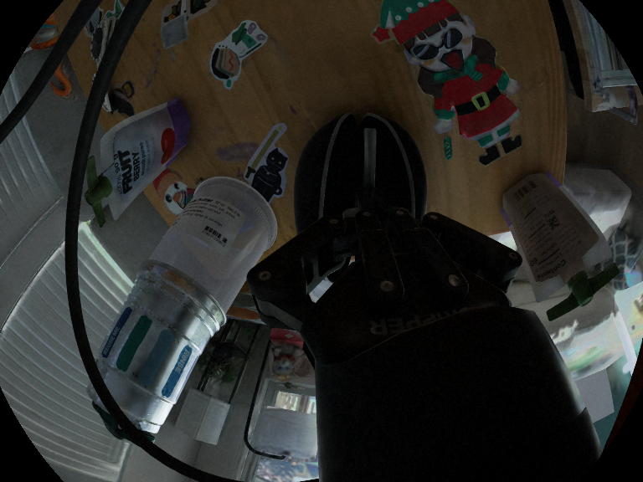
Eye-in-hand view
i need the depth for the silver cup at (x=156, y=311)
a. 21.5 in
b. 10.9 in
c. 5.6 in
c
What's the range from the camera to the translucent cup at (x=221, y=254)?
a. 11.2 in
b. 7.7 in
b
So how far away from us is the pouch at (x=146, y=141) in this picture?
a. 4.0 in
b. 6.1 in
b
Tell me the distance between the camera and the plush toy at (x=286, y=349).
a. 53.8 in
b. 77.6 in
a
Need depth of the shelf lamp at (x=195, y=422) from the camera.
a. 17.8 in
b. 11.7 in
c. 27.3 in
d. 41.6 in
d
